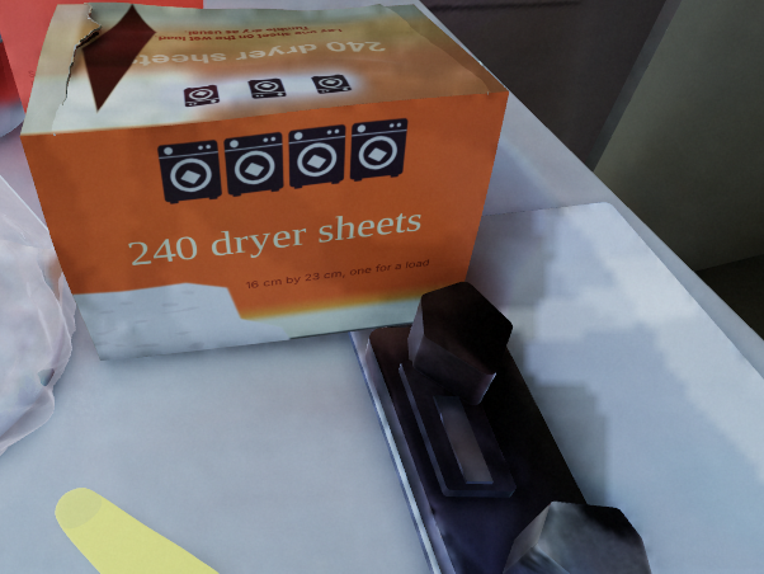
For this image, determine the depth of the orange box at pixel (363,141).
Options: 72 mm | 223 mm | 41 mm | 127 mm
Answer: 223 mm
how far is the black holder at pixel (510,495) from the orange box at pixel (363,141) in real life
Options: 85 mm | 148 mm | 49 mm
Answer: 148 mm
Camera-to-black holder range?
Options: 234 mm | 976 mm | 478 mm
Answer: 234 mm
I'm wondering whether the orange box at pixel (363,141) is less wide than 130 mm.
Options: Yes | No
Answer: No
